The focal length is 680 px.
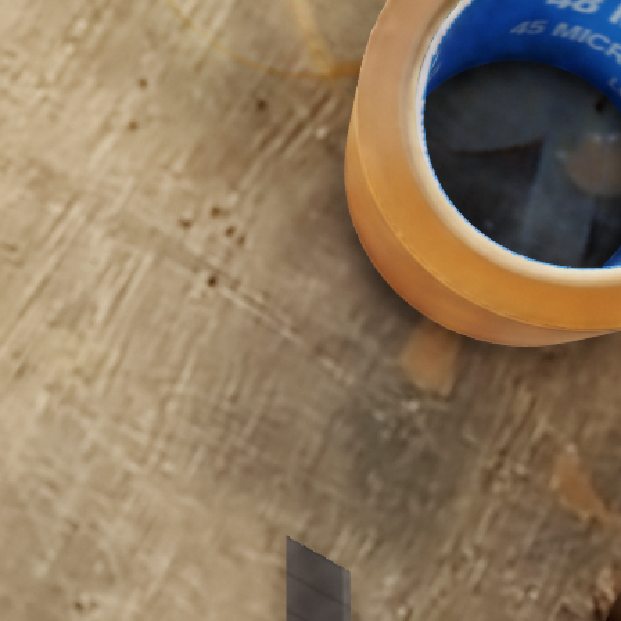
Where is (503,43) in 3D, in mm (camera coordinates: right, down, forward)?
(56, -78, 199)

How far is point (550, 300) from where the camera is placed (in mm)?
155

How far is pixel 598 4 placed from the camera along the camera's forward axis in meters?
0.18

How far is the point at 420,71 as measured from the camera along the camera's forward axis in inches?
6.38

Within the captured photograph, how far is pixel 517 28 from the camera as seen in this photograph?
0.627ft

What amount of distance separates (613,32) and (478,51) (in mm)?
36

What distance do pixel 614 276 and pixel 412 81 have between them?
6.5 centimetres

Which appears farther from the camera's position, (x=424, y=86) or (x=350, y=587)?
(x=350, y=587)

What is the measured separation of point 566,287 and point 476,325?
0.095 feet

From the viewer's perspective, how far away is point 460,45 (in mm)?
187

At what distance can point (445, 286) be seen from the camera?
0.522ft

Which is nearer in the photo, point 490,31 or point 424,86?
point 424,86

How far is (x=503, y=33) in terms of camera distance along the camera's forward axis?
0.633ft

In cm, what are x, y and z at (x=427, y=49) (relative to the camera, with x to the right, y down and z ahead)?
(2.8, -6.2, 16.3)

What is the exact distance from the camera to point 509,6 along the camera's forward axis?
0.585ft

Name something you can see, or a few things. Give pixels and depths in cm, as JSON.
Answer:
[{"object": "dark knife blade", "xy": [330, 588], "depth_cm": 19.0}]

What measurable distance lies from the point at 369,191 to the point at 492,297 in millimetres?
38
